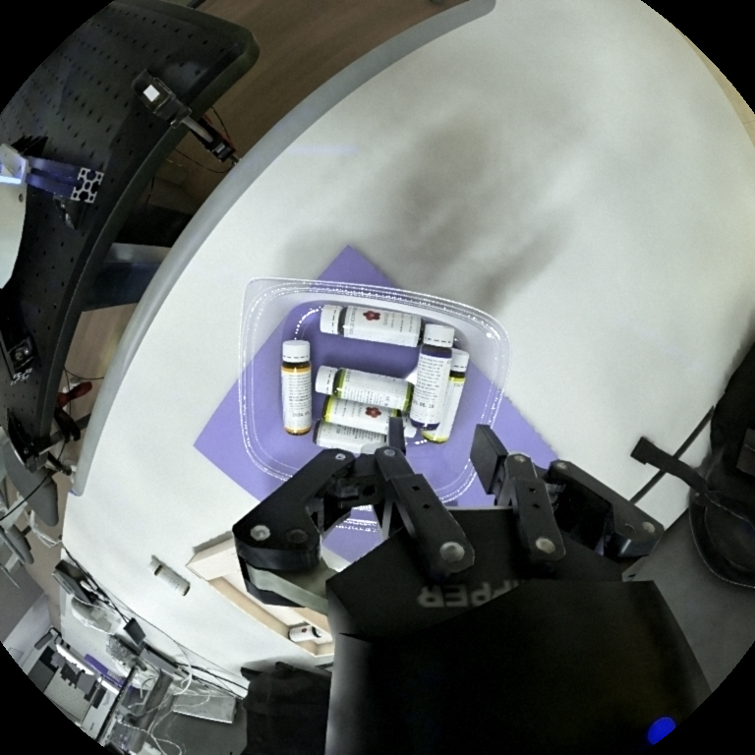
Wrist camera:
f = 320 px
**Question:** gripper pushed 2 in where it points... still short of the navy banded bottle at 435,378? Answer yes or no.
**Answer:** yes

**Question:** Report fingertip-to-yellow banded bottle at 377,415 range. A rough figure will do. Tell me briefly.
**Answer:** Around 4 in to the yellow banded bottle at 377,415.

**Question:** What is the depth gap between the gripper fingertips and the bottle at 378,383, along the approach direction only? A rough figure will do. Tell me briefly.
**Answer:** 3 in forward.

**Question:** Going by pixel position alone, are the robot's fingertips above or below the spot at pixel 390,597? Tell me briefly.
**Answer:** In the frame, the robot's fingertips are above the spot at pixel 390,597.

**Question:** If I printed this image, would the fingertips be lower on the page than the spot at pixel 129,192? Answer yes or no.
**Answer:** Yes.

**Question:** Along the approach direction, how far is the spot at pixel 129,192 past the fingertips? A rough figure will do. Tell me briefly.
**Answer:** Around 3 in forward.

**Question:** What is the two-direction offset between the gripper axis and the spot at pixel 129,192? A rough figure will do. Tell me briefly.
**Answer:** It's 10 in left and 8 in up.

